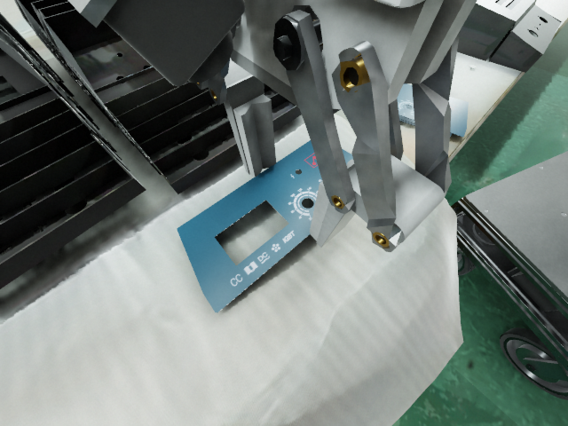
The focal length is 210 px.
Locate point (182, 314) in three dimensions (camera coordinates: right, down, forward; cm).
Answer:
(-5.8, 5.8, 11.9)

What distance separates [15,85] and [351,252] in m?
0.324

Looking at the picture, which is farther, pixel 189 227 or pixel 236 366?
pixel 189 227

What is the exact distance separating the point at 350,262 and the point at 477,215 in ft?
2.102

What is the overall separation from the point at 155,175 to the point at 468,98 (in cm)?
35.6

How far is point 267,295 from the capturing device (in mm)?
127

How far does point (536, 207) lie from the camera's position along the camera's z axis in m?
0.559

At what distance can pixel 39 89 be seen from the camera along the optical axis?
0.186 m

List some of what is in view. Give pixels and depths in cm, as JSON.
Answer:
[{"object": "blue faceplate", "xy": [220, 275], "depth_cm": 12.4}, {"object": "black slatted rack", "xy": [90, 155], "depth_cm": 15.6}]

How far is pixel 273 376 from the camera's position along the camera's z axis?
111mm

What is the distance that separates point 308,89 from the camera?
55 millimetres

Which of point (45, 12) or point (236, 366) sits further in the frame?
point (45, 12)

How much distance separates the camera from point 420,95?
0.061 m

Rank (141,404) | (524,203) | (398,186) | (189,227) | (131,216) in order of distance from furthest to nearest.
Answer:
(524,203) > (131,216) > (189,227) > (141,404) > (398,186)

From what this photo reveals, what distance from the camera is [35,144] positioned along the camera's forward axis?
0.170m

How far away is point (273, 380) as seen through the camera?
0.111 meters

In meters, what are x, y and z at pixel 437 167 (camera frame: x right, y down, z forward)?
(0.053, -0.016, 0.071)

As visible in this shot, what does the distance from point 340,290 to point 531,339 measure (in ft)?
3.077
